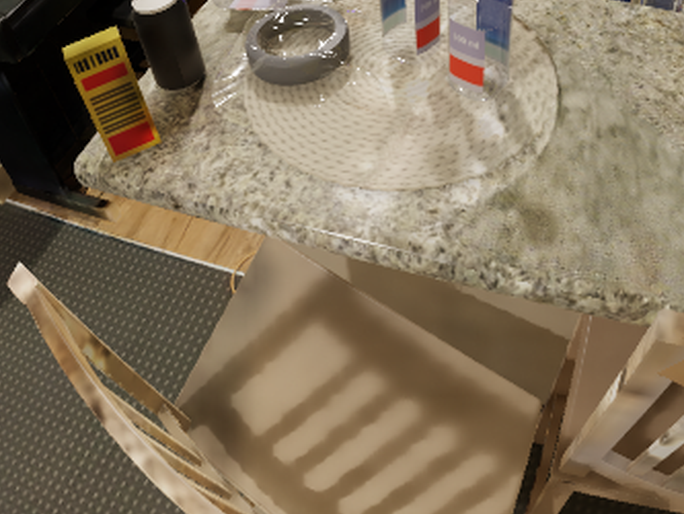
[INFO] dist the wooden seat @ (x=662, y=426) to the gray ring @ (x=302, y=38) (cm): 65.1
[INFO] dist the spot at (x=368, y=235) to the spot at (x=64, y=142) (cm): 179.4
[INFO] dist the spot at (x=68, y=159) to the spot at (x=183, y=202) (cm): 168.0
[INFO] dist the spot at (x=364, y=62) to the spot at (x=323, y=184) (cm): 19.0
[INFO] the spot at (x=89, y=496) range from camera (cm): 147.1
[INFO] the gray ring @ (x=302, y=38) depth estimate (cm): 74.8
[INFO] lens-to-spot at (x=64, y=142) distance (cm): 210.4
